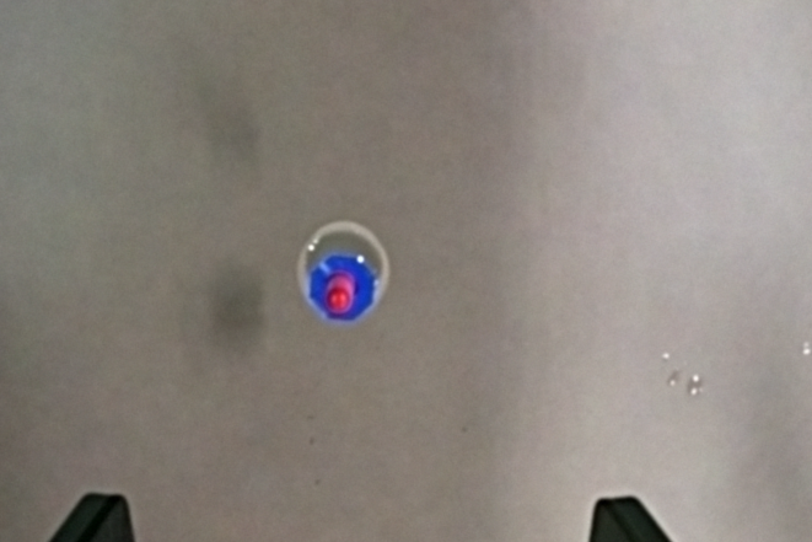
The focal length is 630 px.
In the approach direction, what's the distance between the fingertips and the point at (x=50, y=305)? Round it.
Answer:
35 centimeters.
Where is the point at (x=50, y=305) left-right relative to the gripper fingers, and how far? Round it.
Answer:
24 centimeters left.
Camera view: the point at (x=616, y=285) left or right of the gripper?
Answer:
Right.
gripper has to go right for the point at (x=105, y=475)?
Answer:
No.
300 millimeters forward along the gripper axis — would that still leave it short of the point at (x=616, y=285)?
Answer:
Yes.
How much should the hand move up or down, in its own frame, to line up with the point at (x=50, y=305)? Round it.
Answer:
3 centimeters down.
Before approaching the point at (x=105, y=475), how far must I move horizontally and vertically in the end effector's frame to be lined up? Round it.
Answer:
21 centimeters left, 18 centimeters down.
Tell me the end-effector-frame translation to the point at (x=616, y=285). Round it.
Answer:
20 centimeters right, 2 centimeters down, 35 centimeters forward.
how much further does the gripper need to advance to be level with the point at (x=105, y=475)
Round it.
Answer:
35 centimeters.
